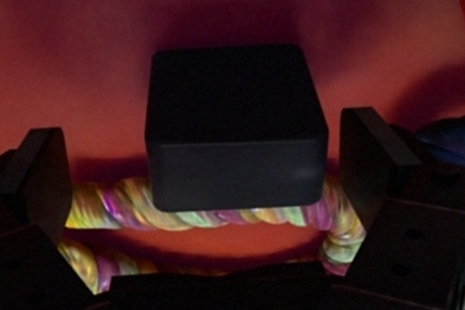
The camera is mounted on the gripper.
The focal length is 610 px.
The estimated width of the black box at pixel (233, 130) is 4.2 cm.
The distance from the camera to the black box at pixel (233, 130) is 13.8 cm.
